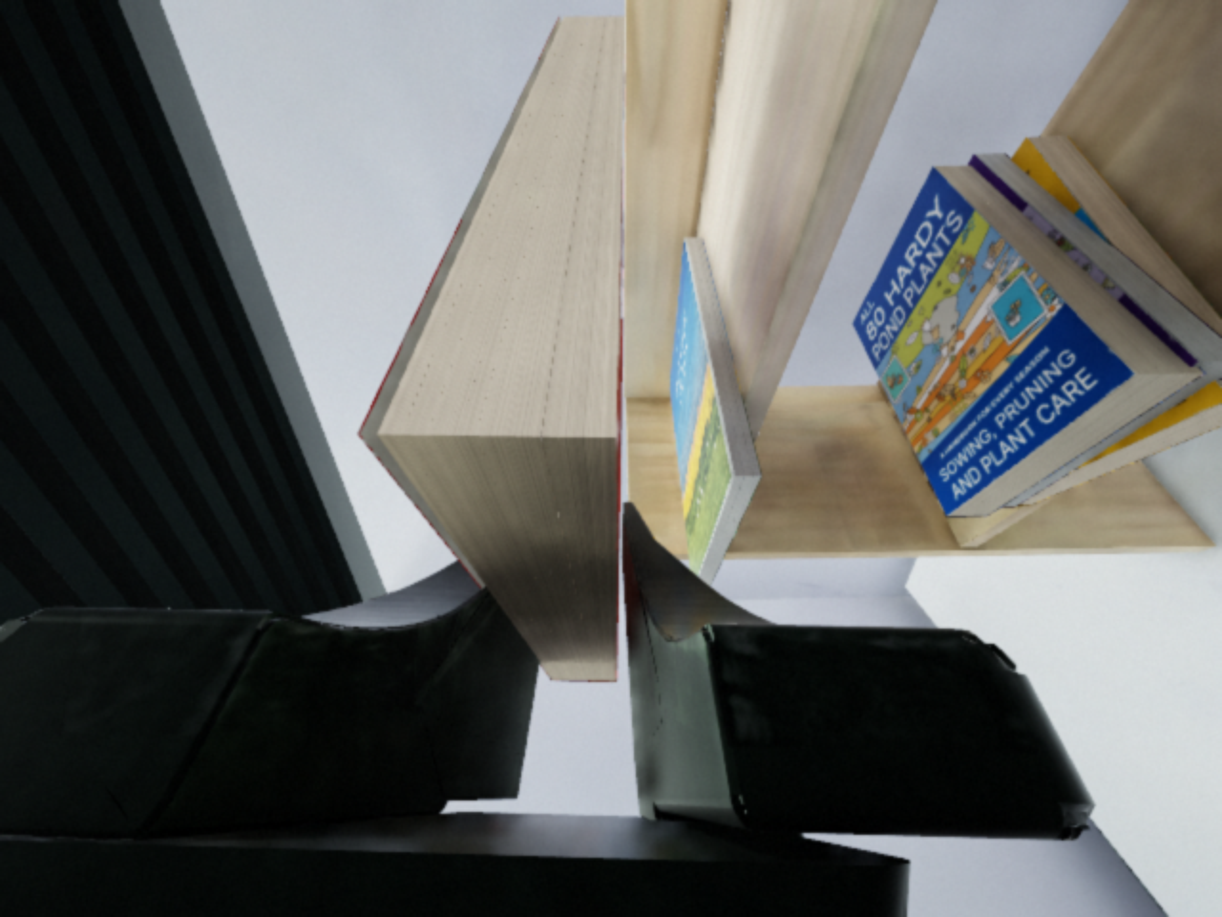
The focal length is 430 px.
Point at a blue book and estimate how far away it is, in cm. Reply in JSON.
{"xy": [988, 285], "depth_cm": 24.8}
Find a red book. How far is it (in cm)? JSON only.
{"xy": [539, 467], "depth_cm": 4.3}
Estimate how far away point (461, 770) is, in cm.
6.5
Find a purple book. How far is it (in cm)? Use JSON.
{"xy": [1138, 300], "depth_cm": 19.9}
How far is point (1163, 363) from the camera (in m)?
0.18
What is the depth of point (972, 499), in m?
0.27
